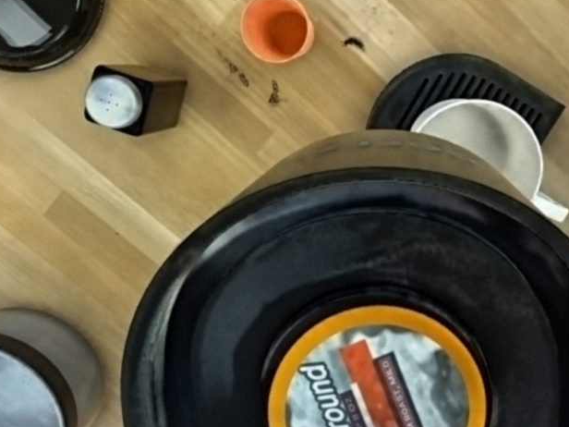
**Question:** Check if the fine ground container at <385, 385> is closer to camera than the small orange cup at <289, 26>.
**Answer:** yep

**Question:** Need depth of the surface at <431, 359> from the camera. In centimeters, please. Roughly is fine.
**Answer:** 12 cm or so.

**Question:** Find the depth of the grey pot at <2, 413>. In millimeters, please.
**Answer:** 491 mm from the camera.

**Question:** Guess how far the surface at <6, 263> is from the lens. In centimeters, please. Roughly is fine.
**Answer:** The surface at <6, 263> sits about 46 cm away.

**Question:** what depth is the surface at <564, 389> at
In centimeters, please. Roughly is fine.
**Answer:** I'd estimate 13 cm.

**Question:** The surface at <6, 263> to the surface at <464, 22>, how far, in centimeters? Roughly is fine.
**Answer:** Best guess: 38 cm.

